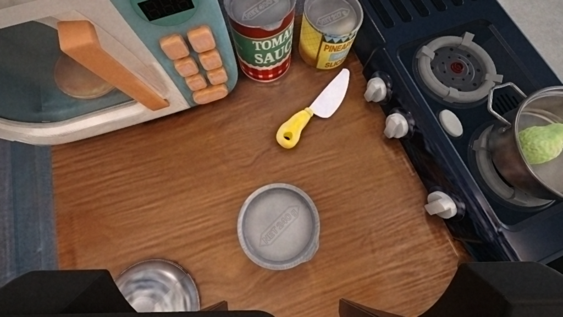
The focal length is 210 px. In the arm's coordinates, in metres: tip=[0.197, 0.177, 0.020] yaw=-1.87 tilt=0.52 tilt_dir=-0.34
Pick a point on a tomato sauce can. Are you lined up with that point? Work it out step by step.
Tomato sauce can: pixel (257, 48)
Where the gripper would land: (281, 273)
Gap right in the image ≈ -0.021 m
Gap up in the image ≈ 0.217 m
Image right, in the arm's axes = (cos(yaw), sin(yaw)) = (cos(-1.87), sin(-1.87)) = (-0.295, -0.956)
Image up, in the arm's axes = (-sin(yaw), cos(yaw)) = (0.956, -0.295)
Move = gap right * image right + gap up * image up = -0.021 * (-0.295, -0.956) + 0.217 * (0.956, -0.295) = (0.214, -0.044) m
Target = tip + move = (0.197, 0.177) + (0.214, -0.044) = (0.411, 0.133) m
Length of the move = sqrt(0.214^2 + (-0.044)^2) = 0.218 m
Lined up (within 0.02 m)? 0.218 >= 0.02, so no
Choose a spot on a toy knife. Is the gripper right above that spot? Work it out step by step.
Toy knife: pixel (329, 104)
Where the gripper would land: (281, 273)
Gap right in the image ≈ 0.060 m
Gap up in the image ≈ 0.184 m
Image right, in the arm's axes = (cos(yaw), sin(yaw)) = (cos(-1.87), sin(-1.87)) = (-0.295, -0.956)
Image up, in the arm's axes = (-sin(yaw), cos(yaw)) = (0.956, -0.295)
Move = gap right * image right + gap up * image up = 0.060 * (-0.295, -0.956) + 0.184 * (0.956, -0.295) = (0.158, -0.112) m
Target = tip + move = (0.197, 0.177) + (0.158, -0.112) = (0.355, 0.065) m
Length of the move = sqrt(0.158^2 + (-0.112)^2) = 0.194 m
Lined up (within 0.02 m)? 0.194 >= 0.02, so no
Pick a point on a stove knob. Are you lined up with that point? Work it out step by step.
Stove knob: pixel (396, 124)
Where the gripper would land: (281, 273)
Gap right in the image ≈ 0.123 m
Gap up in the image ≈ 0.147 m
Image right, in the arm's axes = (cos(yaw), sin(yaw)) = (cos(-1.87), sin(-1.87)) = (-0.295, -0.956)
Image up, in the arm's axes = (-sin(yaw), cos(yaw)) = (0.956, -0.295)
Move = gap right * image right + gap up * image up = 0.123 * (-0.295, -0.956) + 0.147 * (0.956, -0.295) = (0.104, -0.161) m
Target = tip + move = (0.197, 0.177) + (0.104, -0.161) = (0.301, 0.016) m
Length of the move = sqrt(0.104^2 + (-0.161)^2) = 0.192 m
Lined up (within 0.02 m)? 0.192 >= 0.02, so no
